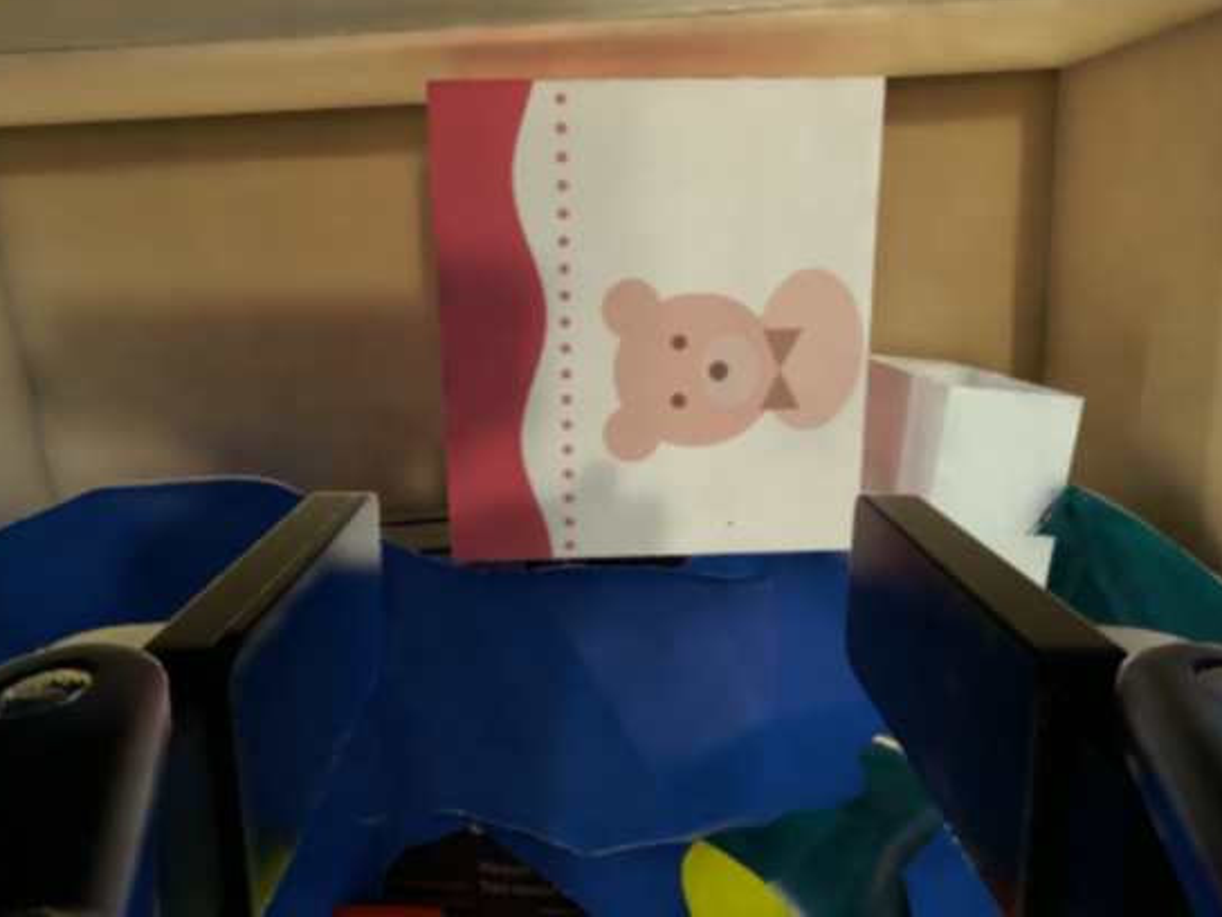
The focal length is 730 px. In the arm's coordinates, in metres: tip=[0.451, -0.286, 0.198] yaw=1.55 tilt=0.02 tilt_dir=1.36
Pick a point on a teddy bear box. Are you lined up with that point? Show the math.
Teddy bear box: at (589, 300)
Spot straight below the gripper: (590, 391)
Error right in the image ~ -0.001 m
Error up in the image ~ 0.025 m
Image right, in the arm's axes = (cos(yaw), sin(yaw)) = (cos(1.55), sin(1.55)) = (0.021, 1.000)
Image up, in the arm's axes = (-sin(yaw), cos(yaw)) = (-1.000, 0.021)
Move = error right * image right + error up * image up = -0.001 * (0.021, 1.000) + 0.025 * (-1.000, 0.021) = (-0.025, 0.000) m
Goal = tip + move = (0.451, -0.286) + (-0.025, 0.000) = (0.426, -0.286) m
Distance to move = sqrt((-0.025)**2 + 0.000**2) = 0.025 m
Lined up (within 0.02 m)? 0.025 >= 0.02, so no
